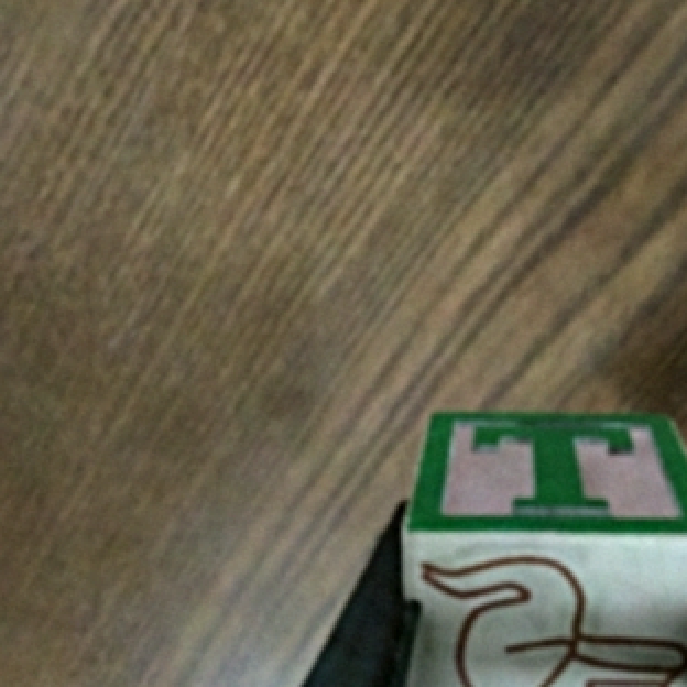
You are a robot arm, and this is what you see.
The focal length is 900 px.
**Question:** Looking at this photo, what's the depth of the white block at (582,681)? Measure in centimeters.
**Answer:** Roughly 8 centimeters.

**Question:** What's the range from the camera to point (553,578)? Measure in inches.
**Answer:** The depth is 3 inches.

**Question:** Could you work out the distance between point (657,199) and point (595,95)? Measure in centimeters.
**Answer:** I get 2 centimeters.

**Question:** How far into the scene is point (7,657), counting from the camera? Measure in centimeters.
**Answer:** It's 20 centimeters away.

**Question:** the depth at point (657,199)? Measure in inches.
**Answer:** The camera is 6 inches from point (657,199).

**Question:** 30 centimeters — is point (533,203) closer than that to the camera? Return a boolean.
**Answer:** True

